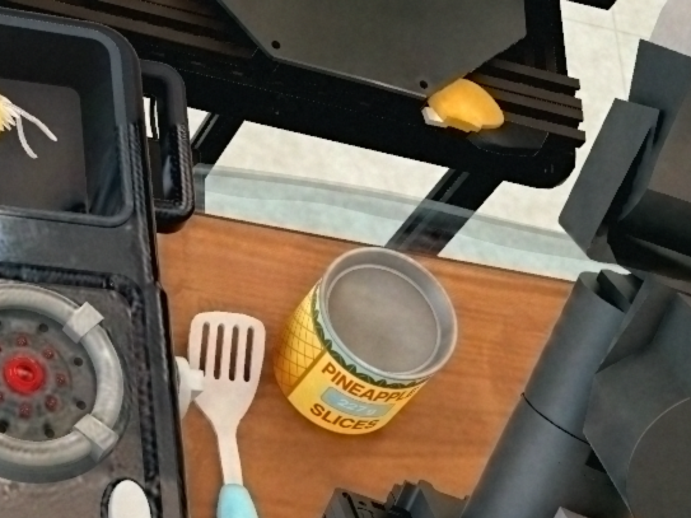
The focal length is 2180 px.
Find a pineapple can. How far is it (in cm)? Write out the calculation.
Pixel: (362, 298)
Edge pixels: (293, 408), (429, 271)
Span in pixels = √((429 − 293)² + (408 − 271)²) = 193 px
Physical span ≈ 8.5 cm
Distance = focal length × physical span / span in pixels = 2180 × 8.5 / 193 = 96.0 cm
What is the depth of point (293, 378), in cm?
95.3
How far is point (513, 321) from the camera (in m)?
1.038
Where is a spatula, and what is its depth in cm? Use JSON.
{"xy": [236, 514], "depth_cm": 91.3}
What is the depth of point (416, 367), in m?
0.938
